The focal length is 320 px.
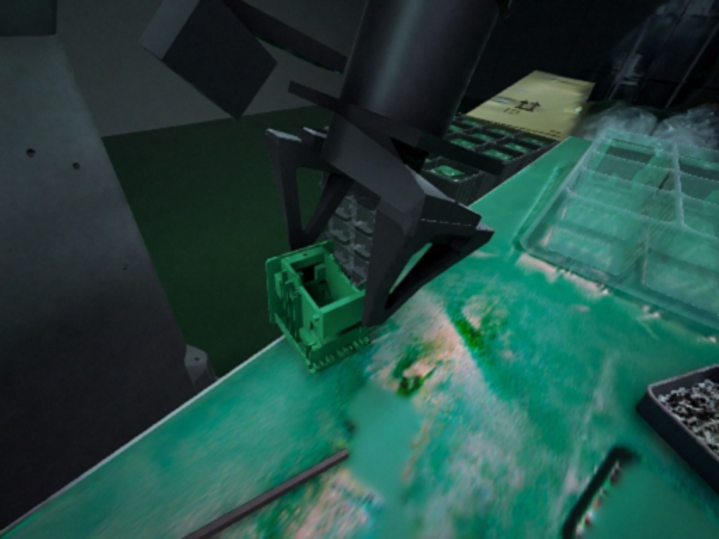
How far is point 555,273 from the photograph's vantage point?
31.6cm

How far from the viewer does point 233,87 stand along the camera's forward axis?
9.7cm

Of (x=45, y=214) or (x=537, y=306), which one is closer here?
(x=45, y=214)

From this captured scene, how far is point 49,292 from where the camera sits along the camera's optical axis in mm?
195

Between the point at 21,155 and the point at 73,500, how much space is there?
0.172 m

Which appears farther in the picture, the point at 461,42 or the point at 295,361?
the point at 295,361

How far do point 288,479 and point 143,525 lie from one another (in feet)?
0.209

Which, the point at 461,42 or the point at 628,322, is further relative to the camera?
the point at 628,322

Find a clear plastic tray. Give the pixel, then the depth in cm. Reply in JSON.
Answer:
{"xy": [611, 233], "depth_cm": 28.9}

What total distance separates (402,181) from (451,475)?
15.2cm

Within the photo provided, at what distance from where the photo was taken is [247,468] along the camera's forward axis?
163mm

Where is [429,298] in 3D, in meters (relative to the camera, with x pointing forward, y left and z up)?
(0.273, -0.059, -0.025)

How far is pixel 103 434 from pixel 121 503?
15.2 cm

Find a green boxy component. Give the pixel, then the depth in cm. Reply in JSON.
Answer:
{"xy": [322, 305], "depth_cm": 22.6}

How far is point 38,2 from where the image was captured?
0.148m

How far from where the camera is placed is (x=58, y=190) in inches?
7.26

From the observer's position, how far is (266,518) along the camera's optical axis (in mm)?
147

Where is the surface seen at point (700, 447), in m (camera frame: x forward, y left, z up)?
(0.171, -0.182, -0.095)

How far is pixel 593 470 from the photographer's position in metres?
0.175
